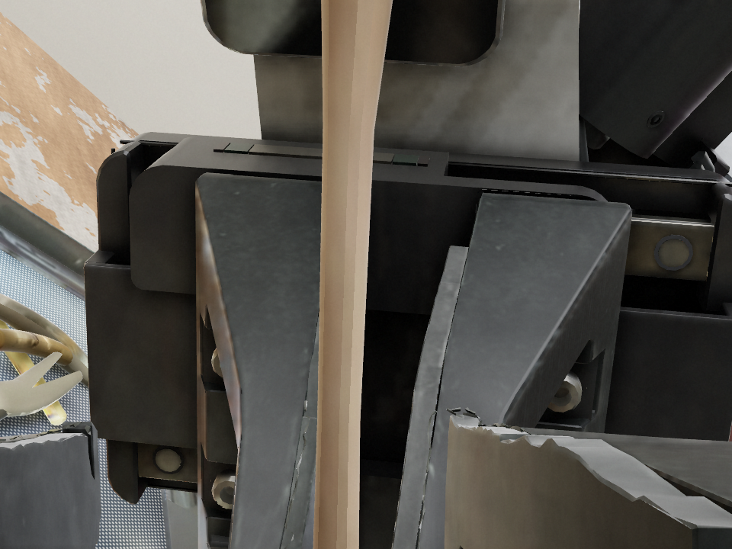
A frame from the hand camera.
### What distance separates the olive-brown pliers at 26,334 from the point at 30,383?
It's about 3 centimetres.

### The point at 391,105 from the point at 445,185, distance?
Roughly 3 centimetres in a straight line.

### Calculate the distance from the point at 521,467 to the point at 482,75.
That's roughly 13 centimetres.

### Estimate depth: the olive-brown pliers at 26,334.
52 centimetres from the camera.

### How far back is the point at 391,105 relative to the point at 355,49, as seen by the camera?
That's about 10 centimetres.

### depth from camera for the point at 482,75
18 centimetres or so.

### Tell me how far into the scene the point at 521,467 sits, measured from the camera.
It's roughly 6 centimetres from the lens.

### What's the z-distance of the point at 312,31 from the camera?
It's 16 centimetres away.

